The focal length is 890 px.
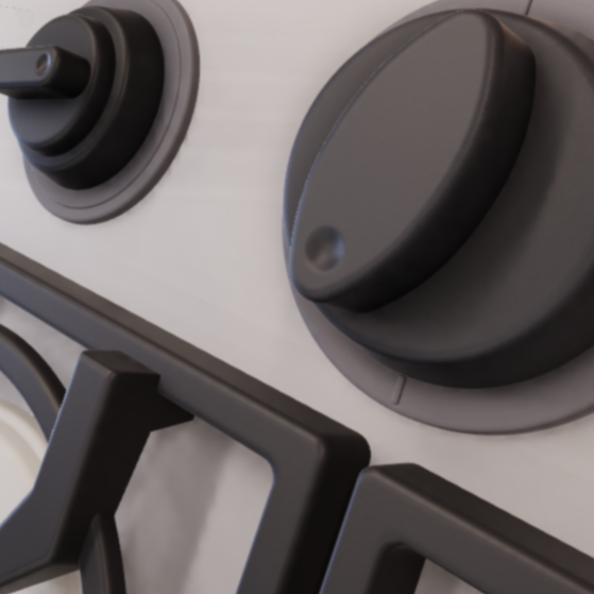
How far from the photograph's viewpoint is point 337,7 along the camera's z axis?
13.7cm

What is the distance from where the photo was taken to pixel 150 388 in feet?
0.436

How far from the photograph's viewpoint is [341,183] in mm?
105

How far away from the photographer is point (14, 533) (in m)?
0.134

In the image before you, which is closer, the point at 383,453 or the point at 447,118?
the point at 447,118

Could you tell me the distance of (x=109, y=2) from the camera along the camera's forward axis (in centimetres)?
16.7

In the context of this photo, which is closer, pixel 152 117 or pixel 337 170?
pixel 337 170

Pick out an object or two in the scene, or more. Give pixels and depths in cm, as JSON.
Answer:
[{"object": "knob", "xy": [91, 129], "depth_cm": 15.1}]

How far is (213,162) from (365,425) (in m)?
0.050

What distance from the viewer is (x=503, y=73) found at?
9.7 cm

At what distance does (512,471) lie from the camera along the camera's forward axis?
4.46 inches

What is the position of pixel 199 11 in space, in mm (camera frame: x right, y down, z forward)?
(-17, -51, 155)

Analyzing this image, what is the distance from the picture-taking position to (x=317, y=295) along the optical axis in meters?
0.106

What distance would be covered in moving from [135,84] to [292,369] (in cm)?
5.7

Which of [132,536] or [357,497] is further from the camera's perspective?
[132,536]

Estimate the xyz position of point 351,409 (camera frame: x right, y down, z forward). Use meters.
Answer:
(0.007, 0.015, 0.126)

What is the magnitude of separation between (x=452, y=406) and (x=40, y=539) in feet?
0.200
